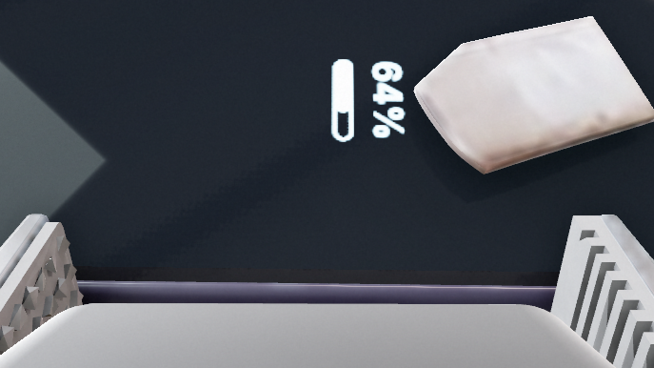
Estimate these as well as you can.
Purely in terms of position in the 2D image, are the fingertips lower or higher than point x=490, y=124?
Lower
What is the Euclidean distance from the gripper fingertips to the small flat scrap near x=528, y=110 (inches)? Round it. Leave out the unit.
2
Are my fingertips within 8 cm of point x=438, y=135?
Yep
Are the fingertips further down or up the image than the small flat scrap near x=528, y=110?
Down
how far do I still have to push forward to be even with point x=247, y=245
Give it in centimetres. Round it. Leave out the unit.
1
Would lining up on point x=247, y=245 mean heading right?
Nope
